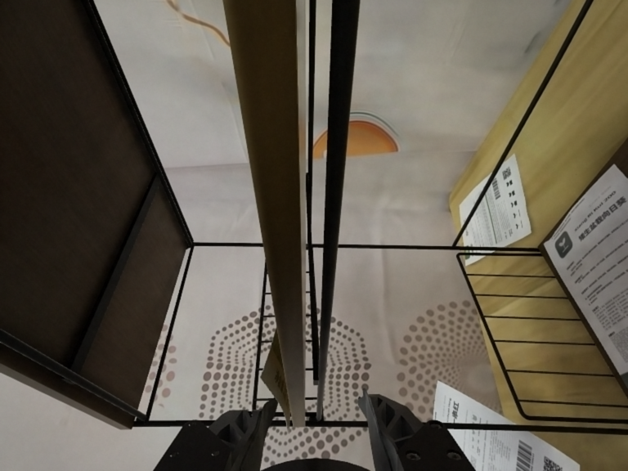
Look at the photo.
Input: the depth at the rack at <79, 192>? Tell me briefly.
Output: Maybe 19.6 centimetres.
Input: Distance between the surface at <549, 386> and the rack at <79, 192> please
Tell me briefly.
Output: Somewhere around 50.3 centimetres.
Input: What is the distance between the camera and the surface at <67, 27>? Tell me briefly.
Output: The surface at <67, 27> sits about 18.7 centimetres away.
